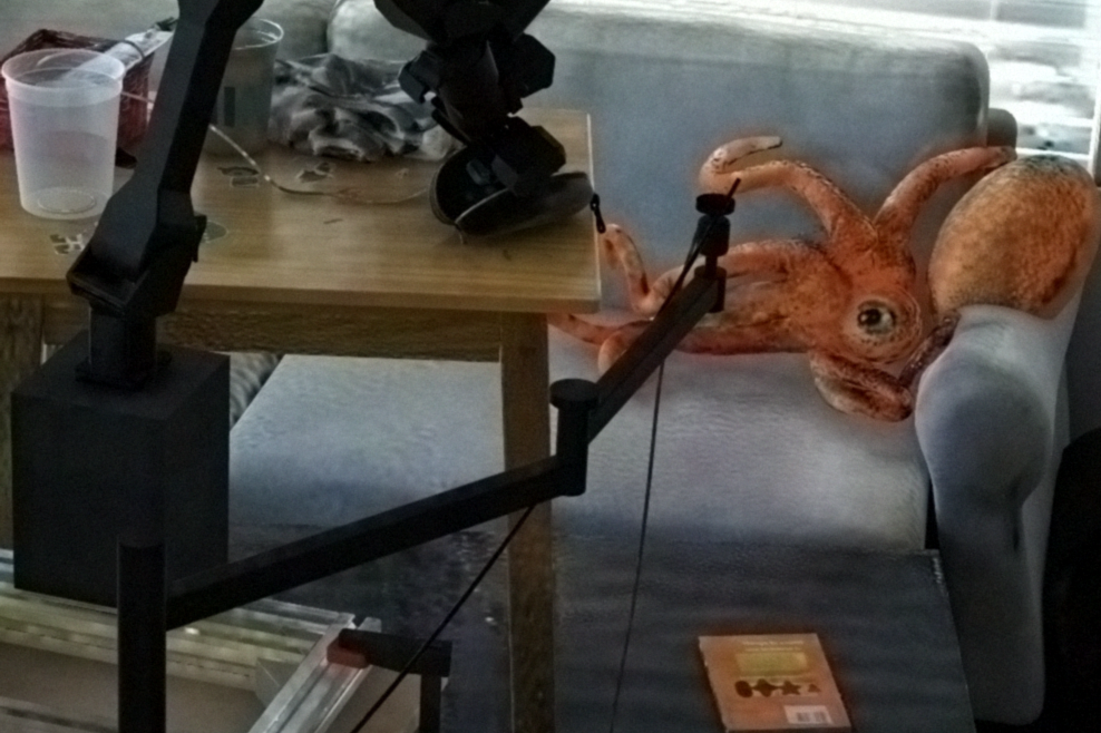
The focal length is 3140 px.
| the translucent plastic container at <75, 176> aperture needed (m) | 0.10 |
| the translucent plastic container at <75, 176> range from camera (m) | 2.98 |
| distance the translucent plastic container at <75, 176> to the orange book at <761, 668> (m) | 0.90 |
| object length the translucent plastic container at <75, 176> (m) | 0.17 |
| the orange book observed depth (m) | 3.33 |
